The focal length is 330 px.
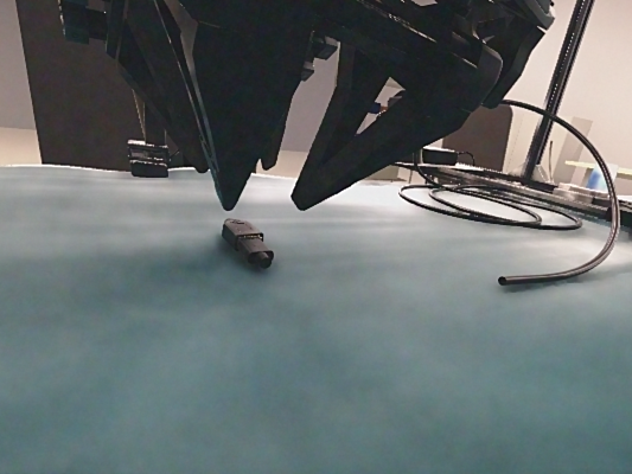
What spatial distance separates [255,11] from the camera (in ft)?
0.218

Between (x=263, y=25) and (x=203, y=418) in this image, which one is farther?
(x=203, y=418)

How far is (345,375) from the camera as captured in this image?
0.109 metres

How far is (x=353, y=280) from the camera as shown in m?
0.175

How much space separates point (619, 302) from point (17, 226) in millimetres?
345

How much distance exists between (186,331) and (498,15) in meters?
0.753

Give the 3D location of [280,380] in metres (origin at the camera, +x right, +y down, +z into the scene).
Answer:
(-0.011, 0.045, 0.104)

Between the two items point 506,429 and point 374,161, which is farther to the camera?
point 374,161

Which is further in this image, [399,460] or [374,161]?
[374,161]

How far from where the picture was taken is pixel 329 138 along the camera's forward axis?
146 millimetres

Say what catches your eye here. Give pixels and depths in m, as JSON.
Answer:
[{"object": "usb plug", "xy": [263, 255], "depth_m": 0.174}]

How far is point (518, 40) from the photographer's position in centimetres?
12.0

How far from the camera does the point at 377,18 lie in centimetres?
8.9

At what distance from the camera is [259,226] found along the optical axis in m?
0.238

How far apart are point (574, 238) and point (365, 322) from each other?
0.289 m

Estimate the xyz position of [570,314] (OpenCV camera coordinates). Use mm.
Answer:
(131, 40, 164)

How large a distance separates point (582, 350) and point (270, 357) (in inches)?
5.15

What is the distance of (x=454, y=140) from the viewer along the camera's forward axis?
5.691 feet
